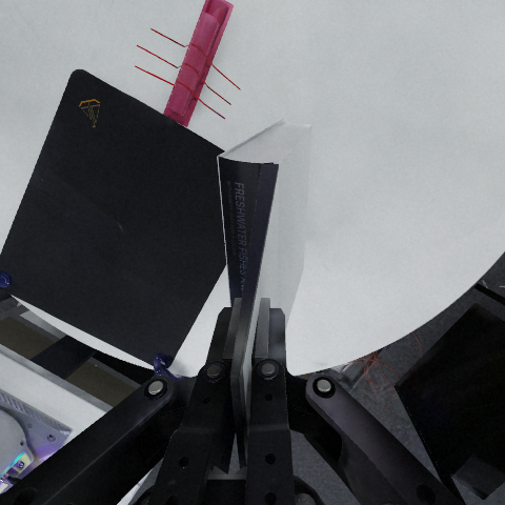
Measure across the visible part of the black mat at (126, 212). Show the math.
Real span: about 43.3 cm
Edge pixels: (70, 324), (173, 120)
Span in pixels = sqrt((173 - 70)^2 + (324 - 120)^2) = 229 px
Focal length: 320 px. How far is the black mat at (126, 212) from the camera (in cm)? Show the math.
Depth = focal length * real span / span in pixels = 320 * 43.3 / 229 = 60.5 cm
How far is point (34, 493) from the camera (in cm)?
8.4
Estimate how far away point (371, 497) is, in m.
0.093
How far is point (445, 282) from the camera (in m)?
0.602
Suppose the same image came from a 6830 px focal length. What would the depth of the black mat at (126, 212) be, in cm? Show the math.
Depth = focal length * real span / span in pixels = 6830 * 43.3 / 229 = 1291.4 cm
